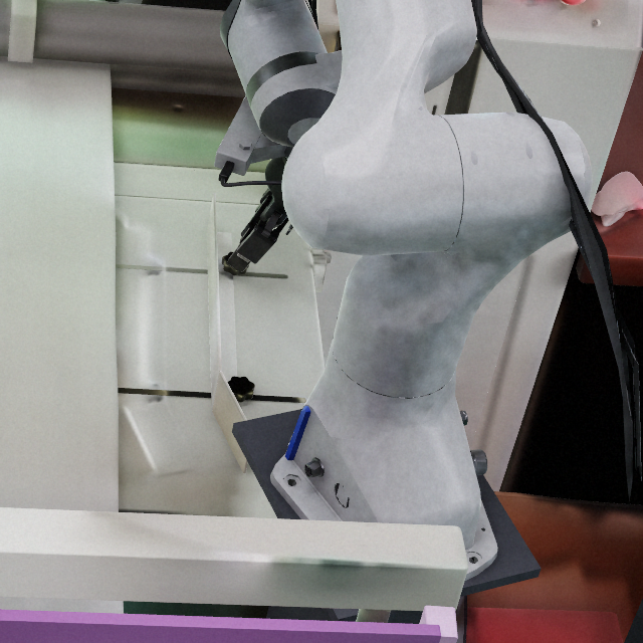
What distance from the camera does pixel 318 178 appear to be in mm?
1692

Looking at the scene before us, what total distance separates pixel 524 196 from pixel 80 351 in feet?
2.602

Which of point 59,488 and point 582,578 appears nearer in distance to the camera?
point 59,488

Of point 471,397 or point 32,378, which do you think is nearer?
point 32,378

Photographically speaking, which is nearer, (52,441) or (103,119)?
(52,441)

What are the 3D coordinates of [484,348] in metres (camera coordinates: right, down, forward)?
(0.213, 0.035, 2.858)

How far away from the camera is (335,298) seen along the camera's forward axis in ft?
9.093

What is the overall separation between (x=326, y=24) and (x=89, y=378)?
0.485 metres

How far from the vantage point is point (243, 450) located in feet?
6.518

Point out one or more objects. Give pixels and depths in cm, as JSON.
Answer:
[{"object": "white side guide", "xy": [219, 311], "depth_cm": 240.1}]

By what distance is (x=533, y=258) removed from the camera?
275.6 centimetres

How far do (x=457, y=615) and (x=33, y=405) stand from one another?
33.22 inches

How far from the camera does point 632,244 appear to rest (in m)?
2.754

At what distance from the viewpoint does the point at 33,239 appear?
2.506 meters

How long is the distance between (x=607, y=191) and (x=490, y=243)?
107.8 cm

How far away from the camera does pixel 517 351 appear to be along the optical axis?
2869mm

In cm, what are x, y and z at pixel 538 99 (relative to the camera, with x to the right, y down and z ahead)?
(25.5, -26.1, 257.9)

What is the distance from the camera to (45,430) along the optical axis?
7.529 feet
